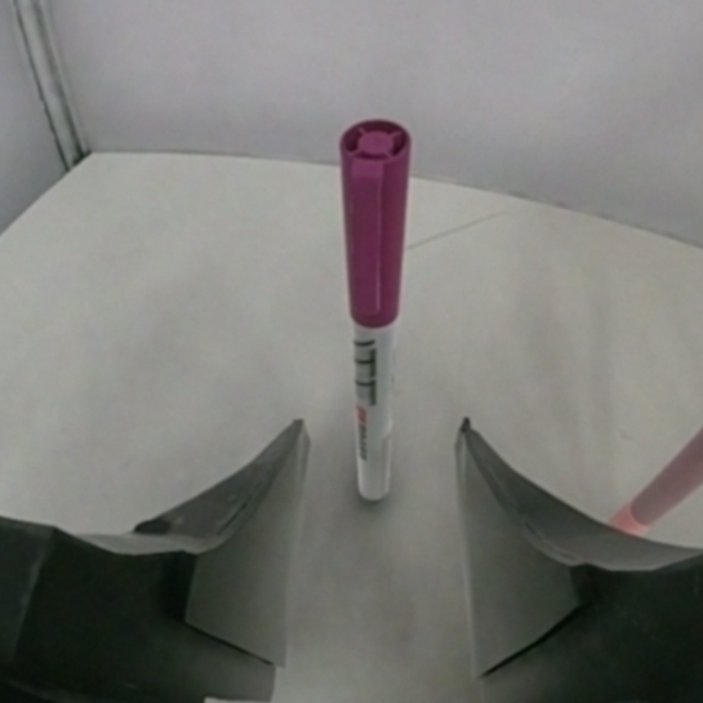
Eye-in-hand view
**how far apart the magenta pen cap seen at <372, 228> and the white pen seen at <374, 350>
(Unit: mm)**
36 mm

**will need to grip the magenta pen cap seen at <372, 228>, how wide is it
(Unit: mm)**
Best guess: 11 mm.

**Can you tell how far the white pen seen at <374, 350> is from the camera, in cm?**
The depth is 10.9 cm.

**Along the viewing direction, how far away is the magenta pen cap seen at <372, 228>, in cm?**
About 7.9 cm.

